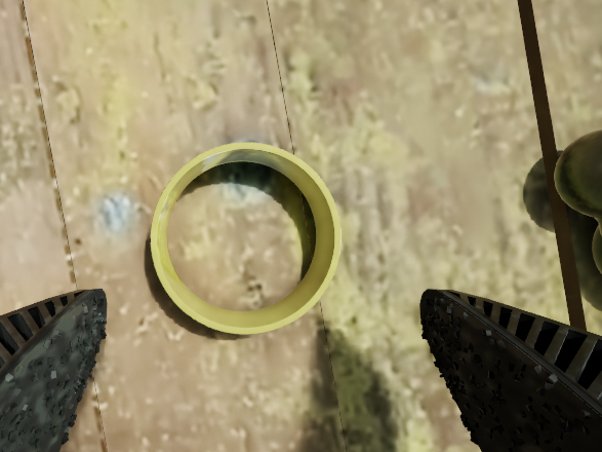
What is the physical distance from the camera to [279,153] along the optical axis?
4.58 inches

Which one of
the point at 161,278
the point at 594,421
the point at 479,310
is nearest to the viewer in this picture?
the point at 594,421

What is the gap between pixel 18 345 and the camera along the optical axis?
5.8 centimetres

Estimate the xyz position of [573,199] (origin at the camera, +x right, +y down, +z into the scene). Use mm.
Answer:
(76, -7, 140)

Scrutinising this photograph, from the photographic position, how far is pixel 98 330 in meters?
0.080

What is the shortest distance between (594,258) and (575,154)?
38 millimetres

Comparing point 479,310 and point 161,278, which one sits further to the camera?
point 161,278

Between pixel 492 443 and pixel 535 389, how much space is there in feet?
0.050

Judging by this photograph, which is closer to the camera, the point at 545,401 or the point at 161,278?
the point at 545,401

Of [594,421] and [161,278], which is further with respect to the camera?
[161,278]

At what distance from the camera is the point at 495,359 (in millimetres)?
74

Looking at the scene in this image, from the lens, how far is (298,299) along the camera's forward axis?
126 mm

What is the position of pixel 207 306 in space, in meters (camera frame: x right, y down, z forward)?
(-0.030, 0.025, 0.129)

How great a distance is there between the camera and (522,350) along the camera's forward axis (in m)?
0.070

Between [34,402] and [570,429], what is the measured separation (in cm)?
7.4

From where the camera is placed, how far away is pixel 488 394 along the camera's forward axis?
0.077 meters

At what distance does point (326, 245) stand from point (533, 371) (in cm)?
6.7

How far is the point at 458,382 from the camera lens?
0.084m

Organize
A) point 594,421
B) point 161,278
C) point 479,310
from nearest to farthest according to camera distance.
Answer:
point 594,421 → point 479,310 → point 161,278

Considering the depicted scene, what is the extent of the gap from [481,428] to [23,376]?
74 mm

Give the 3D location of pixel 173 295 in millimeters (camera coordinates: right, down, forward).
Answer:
(-35, 19, 111)

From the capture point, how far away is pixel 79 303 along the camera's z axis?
0.235 feet
